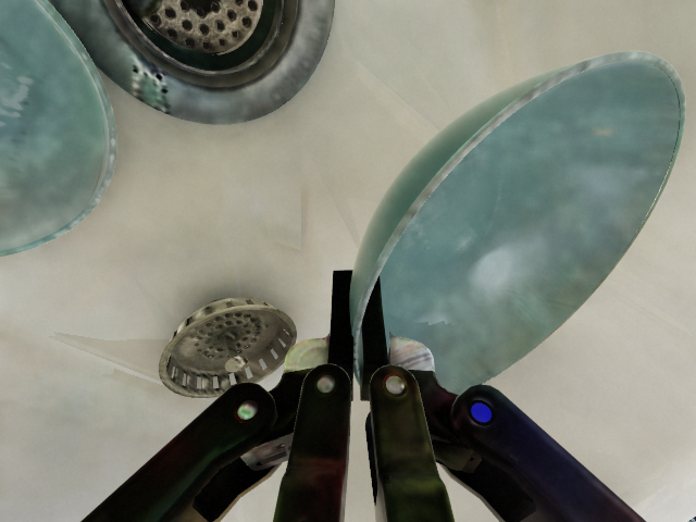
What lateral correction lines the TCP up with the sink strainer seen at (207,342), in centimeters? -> Left 9.5 centimeters
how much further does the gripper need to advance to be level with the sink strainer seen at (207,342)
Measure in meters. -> 0.047 meters
